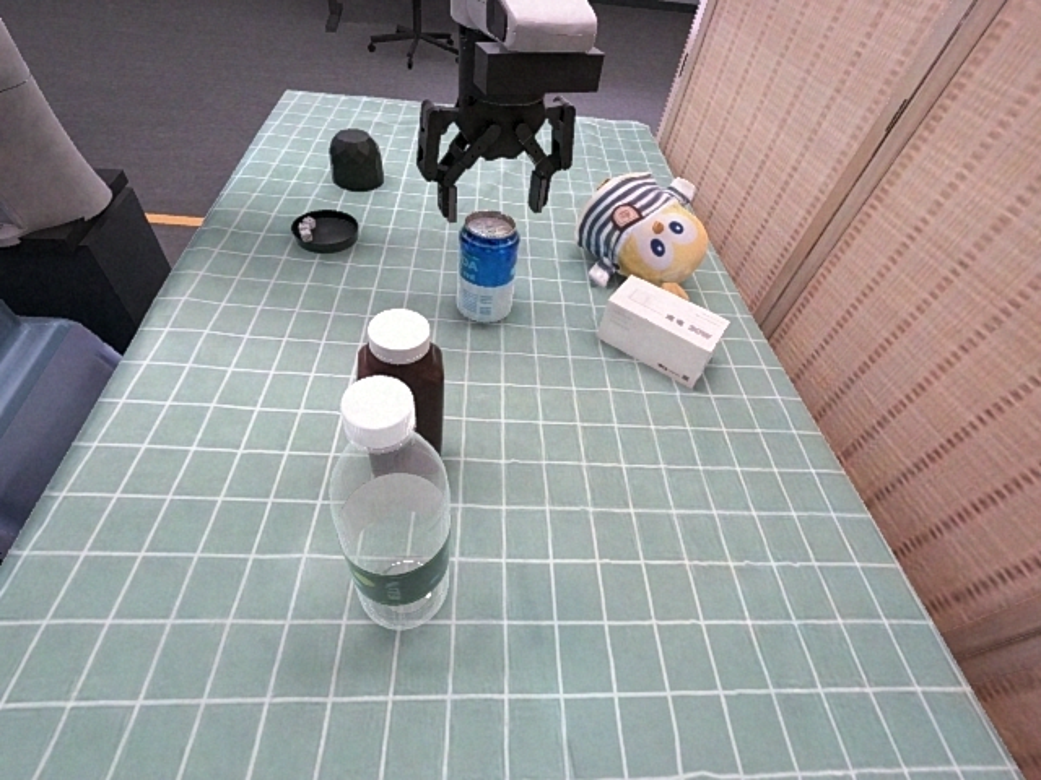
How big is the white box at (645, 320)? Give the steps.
Physical size ~ 12.4 cm
Edge pixels: (608, 301), (712, 356)
Apparent size = sqrt((712 - 608)**2 + (356 - 301)**2) = 118 px
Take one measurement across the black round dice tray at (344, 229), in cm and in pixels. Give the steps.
Physical size ~ 8.5 cm
Edge pixels: (291, 231), (359, 231)
Apparent size = 359 - 291 = 68 px
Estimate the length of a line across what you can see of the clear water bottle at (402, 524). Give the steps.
Physical size ~ 5.9 cm
Edge pixels: (338, 538), (450, 515)
Apparent size = sqrt((450 - 338)**2 + (538 - 515)**2) = 114 px
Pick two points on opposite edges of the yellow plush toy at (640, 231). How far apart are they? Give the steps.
Physical size ~ 16.2 cm
Edge pixels: (577, 221), (707, 243)
Apparent size = sqrt((707 - 577)**2 + (243 - 221)**2) = 132 px
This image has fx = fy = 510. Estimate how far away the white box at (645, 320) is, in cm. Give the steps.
Depth = focal length * physical size / apparent size = 510 * 12.4 / 118 = 53.6 cm
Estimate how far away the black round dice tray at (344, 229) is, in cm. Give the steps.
Depth = focal length * physical size / apparent size = 510 * 8.5 / 68 = 63.8 cm
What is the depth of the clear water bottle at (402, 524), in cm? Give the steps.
Depth = focal length * physical size / apparent size = 510 * 5.9 / 114 = 26.4 cm
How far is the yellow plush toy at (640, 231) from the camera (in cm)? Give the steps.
Depth = focal length * physical size / apparent size = 510 * 16.2 / 132 = 62.6 cm
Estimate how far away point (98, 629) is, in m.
0.338
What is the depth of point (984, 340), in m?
0.522
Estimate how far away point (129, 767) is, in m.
0.297
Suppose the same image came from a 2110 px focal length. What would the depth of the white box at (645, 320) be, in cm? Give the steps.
Depth = focal length * physical size / apparent size = 2110 * 12.4 / 118 = 221.7 cm
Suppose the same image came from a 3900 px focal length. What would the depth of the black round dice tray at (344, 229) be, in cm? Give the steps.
Depth = focal length * physical size / apparent size = 3900 * 8.5 / 68 = 487.5 cm
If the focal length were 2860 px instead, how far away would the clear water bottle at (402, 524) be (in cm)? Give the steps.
Depth = focal length * physical size / apparent size = 2860 * 5.9 / 114 = 148.0 cm
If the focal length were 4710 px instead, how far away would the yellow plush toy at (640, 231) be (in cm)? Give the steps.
Depth = focal length * physical size / apparent size = 4710 * 16.2 / 132 = 578.0 cm
